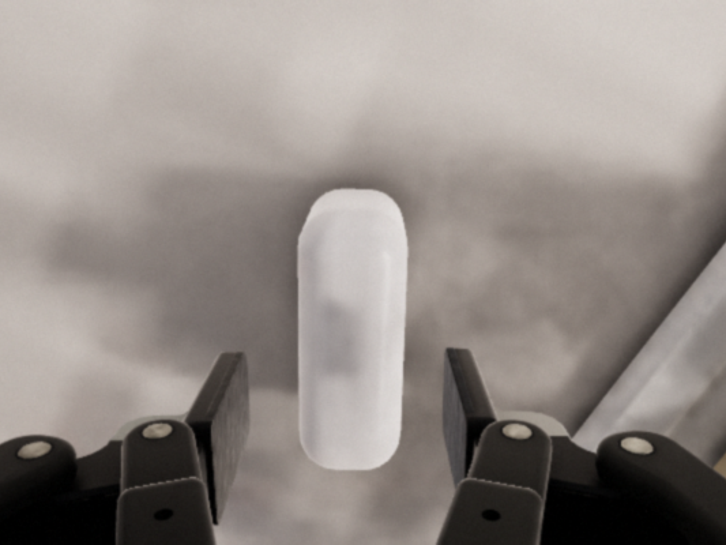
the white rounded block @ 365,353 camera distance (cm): 18.4
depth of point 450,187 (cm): 22.4
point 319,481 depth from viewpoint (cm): 25.5
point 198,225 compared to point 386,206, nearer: point 386,206
